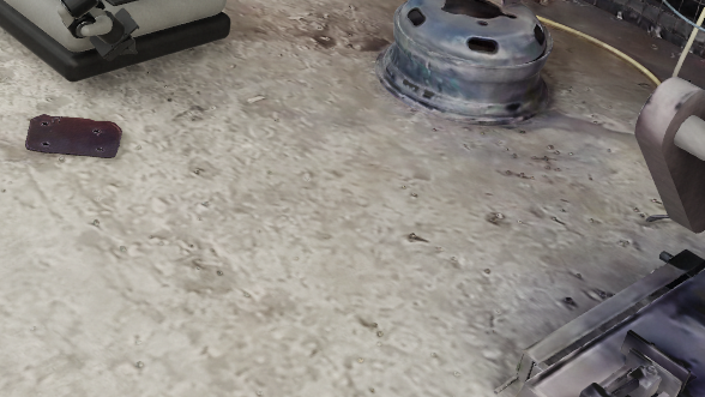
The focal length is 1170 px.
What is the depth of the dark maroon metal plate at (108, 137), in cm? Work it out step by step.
Physical span: about 20.4 cm
Edges: (27, 132), (119, 140)
Span in the image = sqrt((119 - 27)^2 + (140 - 132)^2) = 92 px
Depth = focal length * physical span / span in the image = 1170 * 20.4 / 92 = 259.4 cm
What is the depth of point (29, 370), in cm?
198.8
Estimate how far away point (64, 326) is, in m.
2.087
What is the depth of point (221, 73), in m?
2.919
